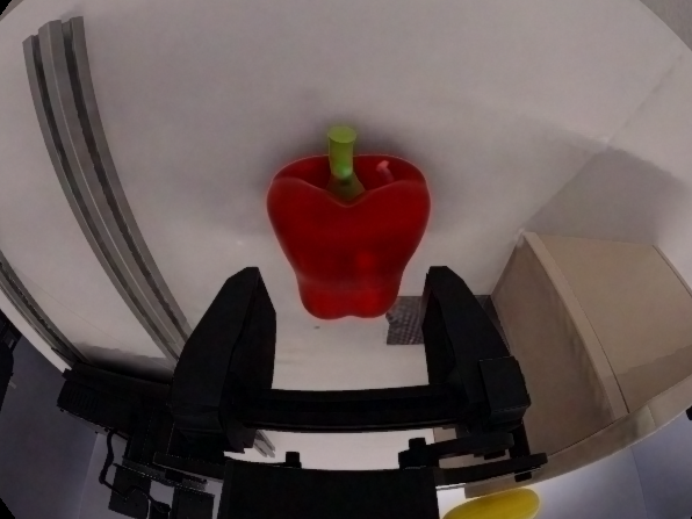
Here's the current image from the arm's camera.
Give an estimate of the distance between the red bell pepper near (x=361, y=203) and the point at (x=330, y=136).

~0.8 in

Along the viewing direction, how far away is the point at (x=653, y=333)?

~2.9 in

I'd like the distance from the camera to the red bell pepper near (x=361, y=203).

~3.0 in

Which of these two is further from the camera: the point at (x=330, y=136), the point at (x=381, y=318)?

the point at (x=381, y=318)

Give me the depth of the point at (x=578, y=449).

~2.5 in

